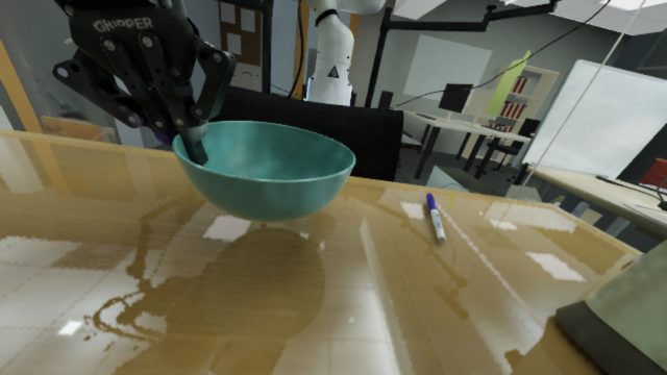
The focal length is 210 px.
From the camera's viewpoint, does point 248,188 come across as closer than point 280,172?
Yes

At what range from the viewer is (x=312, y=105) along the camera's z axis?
502mm

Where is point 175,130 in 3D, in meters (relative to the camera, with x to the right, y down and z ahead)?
(-0.144, -0.052, 0.189)

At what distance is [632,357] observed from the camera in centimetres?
16.0

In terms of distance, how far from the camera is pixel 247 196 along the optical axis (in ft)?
0.49

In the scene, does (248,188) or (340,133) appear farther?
(340,133)

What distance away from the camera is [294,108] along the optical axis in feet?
1.59

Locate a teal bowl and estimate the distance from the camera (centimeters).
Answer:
(261, 188), 14.6 centimeters

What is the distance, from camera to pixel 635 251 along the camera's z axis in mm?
361

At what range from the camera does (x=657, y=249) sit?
15.9 cm

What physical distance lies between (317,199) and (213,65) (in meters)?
0.14

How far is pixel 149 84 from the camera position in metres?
0.17

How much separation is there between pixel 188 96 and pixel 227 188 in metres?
0.11

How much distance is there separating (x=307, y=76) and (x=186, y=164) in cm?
156.0

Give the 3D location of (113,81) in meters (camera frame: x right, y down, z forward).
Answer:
(-0.191, -0.092, 0.179)

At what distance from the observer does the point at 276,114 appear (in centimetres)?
47.2

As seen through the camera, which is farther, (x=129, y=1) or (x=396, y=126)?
(x=396, y=126)

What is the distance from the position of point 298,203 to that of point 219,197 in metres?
0.06
